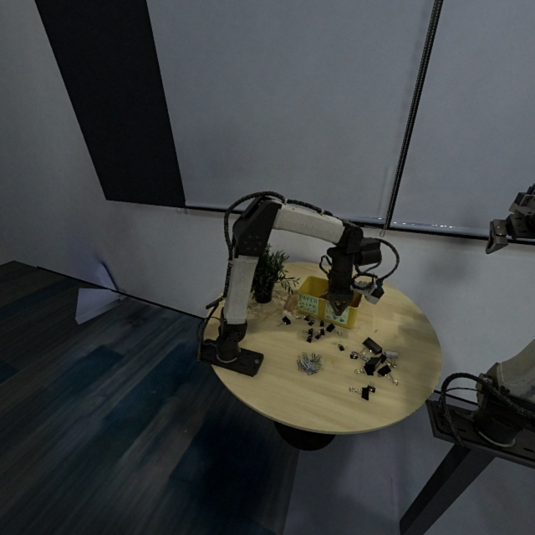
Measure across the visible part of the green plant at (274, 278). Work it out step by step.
Real size ~ 21.7 cm
Opposite edges: (262, 303), (286, 254)
Apparent size = sqrt((286 - 262)**2 + (303 - 254)**2) = 55 px
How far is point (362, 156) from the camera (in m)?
0.894
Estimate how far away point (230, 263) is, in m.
0.541
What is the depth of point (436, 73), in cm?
71.7
